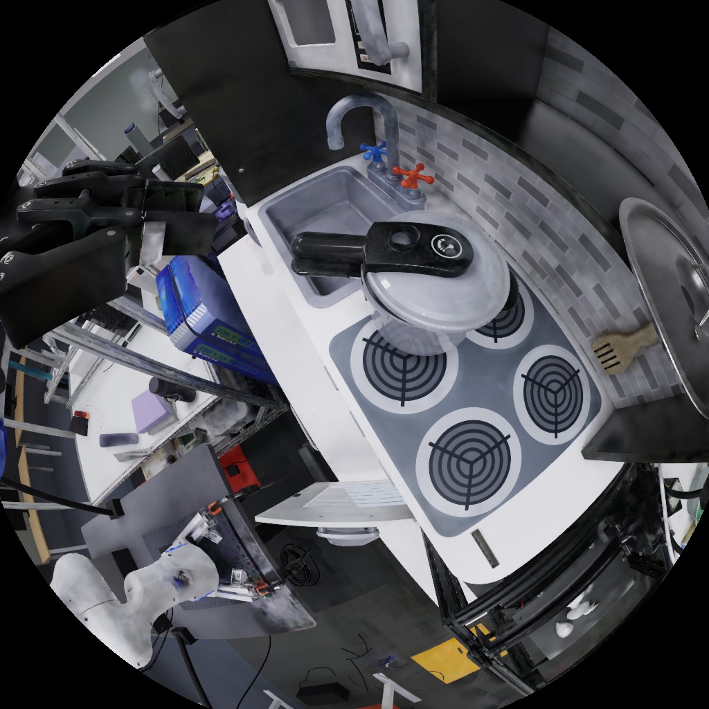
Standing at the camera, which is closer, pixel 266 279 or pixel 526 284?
pixel 526 284

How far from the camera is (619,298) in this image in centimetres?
16.1

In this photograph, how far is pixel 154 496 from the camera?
59.3 centimetres

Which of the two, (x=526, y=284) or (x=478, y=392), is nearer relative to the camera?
(x=478, y=392)

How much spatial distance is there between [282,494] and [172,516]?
1089 millimetres

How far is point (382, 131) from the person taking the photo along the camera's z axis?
348mm

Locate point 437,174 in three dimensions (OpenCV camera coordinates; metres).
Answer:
(0.125, -0.271, 0.319)

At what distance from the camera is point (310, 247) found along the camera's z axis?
208 mm

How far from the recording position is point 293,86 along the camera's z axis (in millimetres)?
232

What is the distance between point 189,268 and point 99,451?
1390mm

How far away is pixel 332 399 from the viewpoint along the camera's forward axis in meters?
0.81

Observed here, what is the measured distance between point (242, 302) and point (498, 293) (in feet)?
3.20

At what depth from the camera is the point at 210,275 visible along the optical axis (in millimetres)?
1078

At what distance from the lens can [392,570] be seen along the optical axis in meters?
1.30

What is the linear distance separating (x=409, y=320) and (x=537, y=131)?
0.543ft

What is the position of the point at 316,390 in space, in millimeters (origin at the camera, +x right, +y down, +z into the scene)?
(-119, 113, 825)

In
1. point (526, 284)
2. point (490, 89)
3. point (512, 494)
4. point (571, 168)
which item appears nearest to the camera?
point (571, 168)
